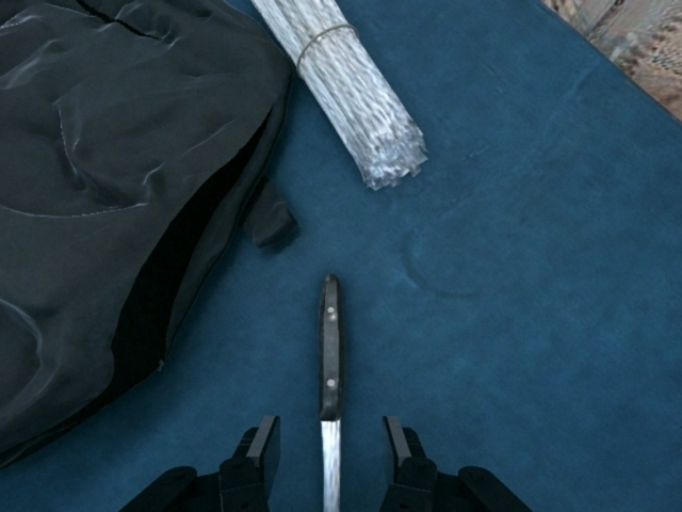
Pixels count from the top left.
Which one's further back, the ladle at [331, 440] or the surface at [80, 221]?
ladle at [331, 440]

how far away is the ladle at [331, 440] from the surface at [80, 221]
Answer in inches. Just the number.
8.0

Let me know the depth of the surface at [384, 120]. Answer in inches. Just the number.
10.9

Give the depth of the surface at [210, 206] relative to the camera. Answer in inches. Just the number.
12.5

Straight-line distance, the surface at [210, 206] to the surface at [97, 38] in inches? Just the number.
6.1

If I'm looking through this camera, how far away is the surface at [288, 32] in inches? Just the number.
11.8

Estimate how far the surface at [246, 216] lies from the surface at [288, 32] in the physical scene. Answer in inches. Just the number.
5.5

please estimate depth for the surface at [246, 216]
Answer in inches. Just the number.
12.3

